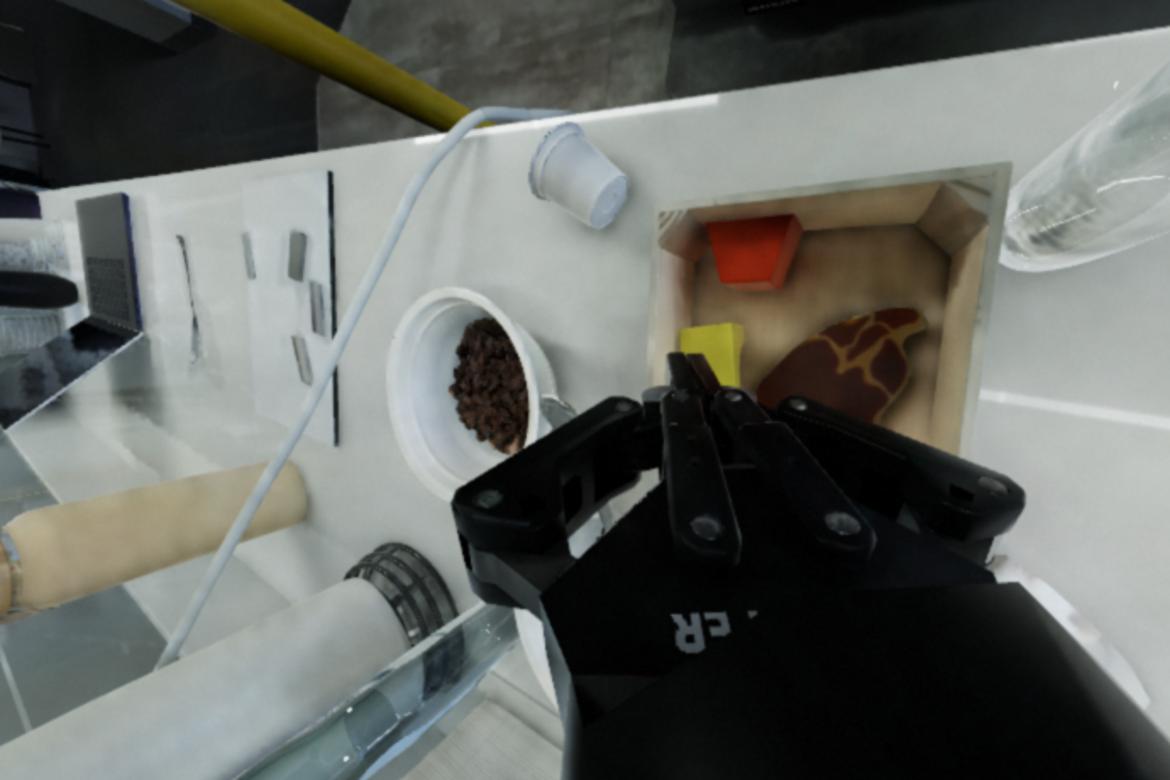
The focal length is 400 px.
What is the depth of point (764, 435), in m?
0.100
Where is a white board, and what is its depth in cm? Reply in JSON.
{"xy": [302, 230], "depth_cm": 45.0}
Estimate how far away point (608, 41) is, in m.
1.189
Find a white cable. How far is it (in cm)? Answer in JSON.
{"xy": [258, 491], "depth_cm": 30.6}
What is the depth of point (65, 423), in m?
1.069
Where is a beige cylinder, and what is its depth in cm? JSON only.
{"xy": [85, 549], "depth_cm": 36.5}
